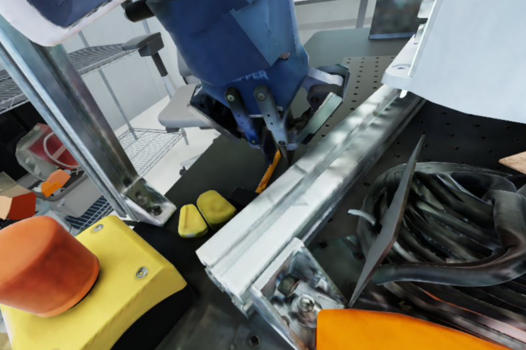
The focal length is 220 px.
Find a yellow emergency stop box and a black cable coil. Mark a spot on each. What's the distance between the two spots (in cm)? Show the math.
Yellow emergency stop box: at (55, 318), depth ≈ 11.0 cm
Black cable coil: at (479, 264), depth ≈ 8.8 cm
Gap across the image ≈ 19.3 cm
Depth gap = 11.0 - 8.8 = 2.2 cm
Straight-line distance = √(gap across the image² + depth gap²) = √(19.3² + 2.2²) = 19.4 cm
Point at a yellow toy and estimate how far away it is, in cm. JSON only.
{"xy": [193, 227], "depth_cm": 19.8}
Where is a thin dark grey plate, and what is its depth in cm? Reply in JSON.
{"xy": [388, 238], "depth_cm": 9.1}
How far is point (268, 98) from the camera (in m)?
0.16
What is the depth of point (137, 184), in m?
0.21
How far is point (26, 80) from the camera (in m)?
0.15
